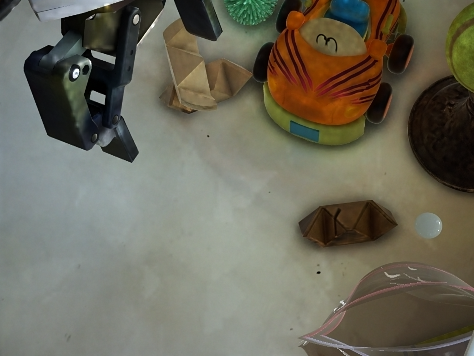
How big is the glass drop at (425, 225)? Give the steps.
Physical span ≈ 1.9 cm
Opposite edges: (414, 225), (442, 225)
Span in the image = 442 - 414 = 28 px
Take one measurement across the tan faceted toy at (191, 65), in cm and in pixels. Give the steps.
Physical span ≈ 2.5 cm
Opposite edges: (170, 72), (204, 62)
Span in the image = sqrt((204 - 170)^2 + (72 - 62)^2) = 35 px
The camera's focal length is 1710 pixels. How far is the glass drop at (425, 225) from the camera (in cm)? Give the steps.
Distance = focal length * physical span / span in the image = 1710 * 1.9 / 28 = 116.0 cm
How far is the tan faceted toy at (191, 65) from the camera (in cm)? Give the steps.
Distance = focal length * physical span / span in the image = 1710 * 2.5 / 35 = 122.1 cm
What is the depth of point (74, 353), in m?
1.13
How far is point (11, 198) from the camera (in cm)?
118.0
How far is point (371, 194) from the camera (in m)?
1.18
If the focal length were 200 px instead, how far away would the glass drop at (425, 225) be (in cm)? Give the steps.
Distance = focal length * physical span / span in the image = 200 * 1.9 / 28 = 13.6 cm
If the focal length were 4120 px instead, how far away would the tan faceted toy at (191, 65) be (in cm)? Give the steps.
Distance = focal length * physical span / span in the image = 4120 * 2.5 / 35 = 294.3 cm
